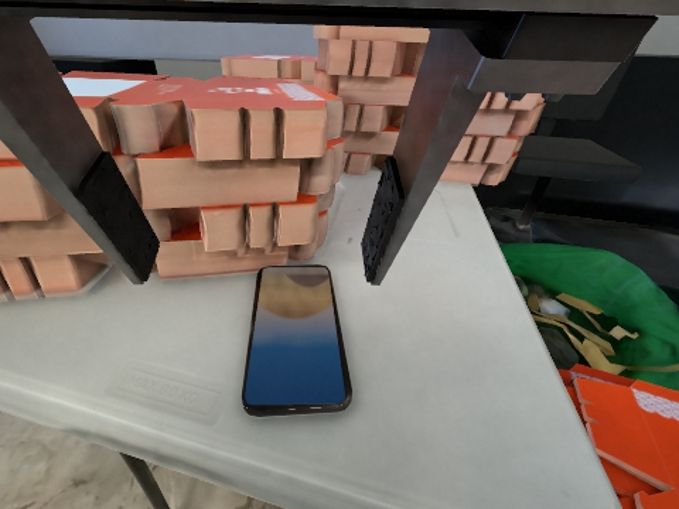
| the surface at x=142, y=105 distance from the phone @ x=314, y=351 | 25.4 cm |
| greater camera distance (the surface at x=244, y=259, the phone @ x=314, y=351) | The surface at x=244, y=259 |
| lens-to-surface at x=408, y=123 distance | 9.8 cm |
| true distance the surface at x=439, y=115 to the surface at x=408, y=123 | 2.1 cm |
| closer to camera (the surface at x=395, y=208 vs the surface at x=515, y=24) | The surface at x=515, y=24 |
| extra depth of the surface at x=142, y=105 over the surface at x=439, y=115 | 16.5 cm |
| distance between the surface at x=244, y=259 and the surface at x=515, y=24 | 31.6 cm |
